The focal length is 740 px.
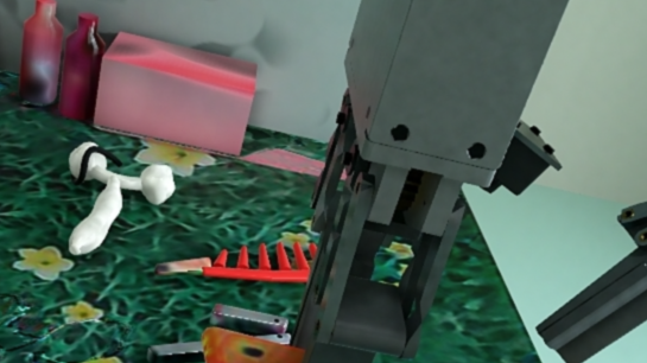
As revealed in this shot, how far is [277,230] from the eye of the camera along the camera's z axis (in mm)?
642

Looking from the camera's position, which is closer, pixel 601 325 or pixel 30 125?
pixel 601 325

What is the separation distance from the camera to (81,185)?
622 millimetres

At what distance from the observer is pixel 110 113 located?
0.721 meters

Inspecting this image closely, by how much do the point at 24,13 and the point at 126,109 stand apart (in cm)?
16.0

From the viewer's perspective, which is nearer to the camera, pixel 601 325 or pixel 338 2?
pixel 601 325

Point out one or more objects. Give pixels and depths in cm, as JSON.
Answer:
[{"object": "red comb", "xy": [299, 274], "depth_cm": 57.8}, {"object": "multitool pliers", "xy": [255, 318], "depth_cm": 50.9}, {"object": "pink box", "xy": [203, 104], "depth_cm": 72.1}, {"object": "pinkish bottle", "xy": [48, 61], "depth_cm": 71.5}]

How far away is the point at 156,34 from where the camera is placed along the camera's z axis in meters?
0.777

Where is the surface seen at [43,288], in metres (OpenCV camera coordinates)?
(-0.188, 0.072, 0.497)

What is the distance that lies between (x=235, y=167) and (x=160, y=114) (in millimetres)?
90

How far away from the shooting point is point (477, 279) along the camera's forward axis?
659 mm

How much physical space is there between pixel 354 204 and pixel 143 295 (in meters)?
0.329

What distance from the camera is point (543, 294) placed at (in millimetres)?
2165

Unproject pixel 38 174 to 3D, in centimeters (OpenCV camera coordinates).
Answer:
(-23.9, -0.5, 61.9)

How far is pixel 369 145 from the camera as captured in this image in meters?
0.212

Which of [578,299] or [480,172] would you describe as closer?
[480,172]

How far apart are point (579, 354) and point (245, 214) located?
36.5cm

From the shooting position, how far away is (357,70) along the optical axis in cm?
25.3
